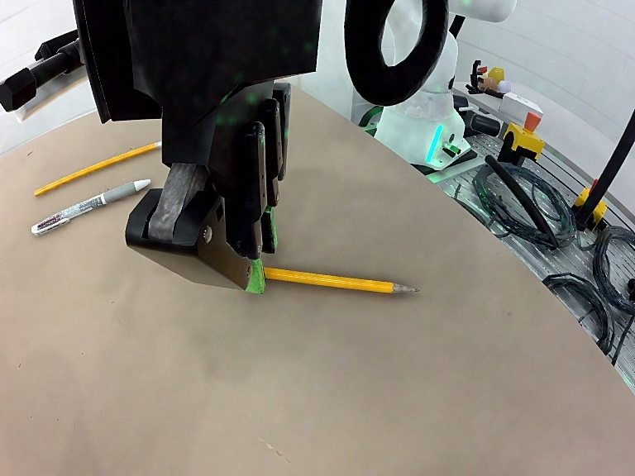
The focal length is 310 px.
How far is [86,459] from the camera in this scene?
10.6 cm

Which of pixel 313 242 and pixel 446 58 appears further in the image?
pixel 446 58

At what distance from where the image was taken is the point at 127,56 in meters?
0.077

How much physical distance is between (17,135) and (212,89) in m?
1.738

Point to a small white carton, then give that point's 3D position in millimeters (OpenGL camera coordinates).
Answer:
[513, 107], at (529, 352, -659)

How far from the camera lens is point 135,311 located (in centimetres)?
17.8

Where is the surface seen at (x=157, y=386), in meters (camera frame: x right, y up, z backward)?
(-0.093, -0.086, -0.147)

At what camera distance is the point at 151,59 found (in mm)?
70

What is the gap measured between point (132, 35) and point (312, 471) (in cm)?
19.6

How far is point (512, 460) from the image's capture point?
0.387 ft

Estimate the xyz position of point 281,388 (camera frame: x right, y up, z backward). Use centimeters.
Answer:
(-2.0, -8.3, -15.3)

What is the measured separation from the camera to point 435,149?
527 millimetres

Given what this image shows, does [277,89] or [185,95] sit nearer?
[185,95]

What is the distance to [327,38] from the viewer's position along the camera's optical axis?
1.409 m

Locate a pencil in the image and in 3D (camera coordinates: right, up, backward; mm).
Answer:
[286, 276], at (-20, -25, -198)

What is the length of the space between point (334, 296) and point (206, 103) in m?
0.147

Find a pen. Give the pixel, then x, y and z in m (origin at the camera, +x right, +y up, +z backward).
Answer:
(85, 205), at (-0.225, 0.032, -0.236)

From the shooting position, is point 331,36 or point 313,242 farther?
point 331,36

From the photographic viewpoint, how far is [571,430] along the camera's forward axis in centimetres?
12.3

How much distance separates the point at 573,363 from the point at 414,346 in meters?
0.132
